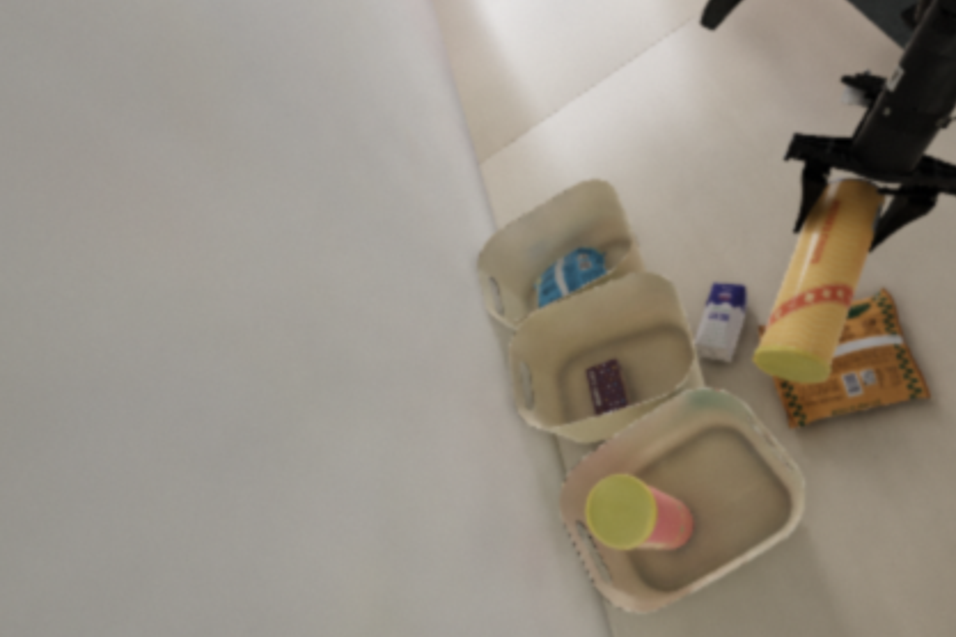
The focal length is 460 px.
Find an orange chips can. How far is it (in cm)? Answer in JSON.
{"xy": [840, 227], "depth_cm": 45.9}
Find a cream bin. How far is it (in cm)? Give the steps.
Pixel: (594, 207)
Endpoints: (481, 284), (628, 220)
Apparent size = sqrt((628 - 481)**2 + (284 - 220)**2) = 160 px
True size ~ 25.4 cm
Distance from the camera = focal length * true size / apparent size = 460 * 25.4 / 160 = 73.0 cm
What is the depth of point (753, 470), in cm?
58.9
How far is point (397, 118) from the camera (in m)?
0.718
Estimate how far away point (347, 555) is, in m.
0.299
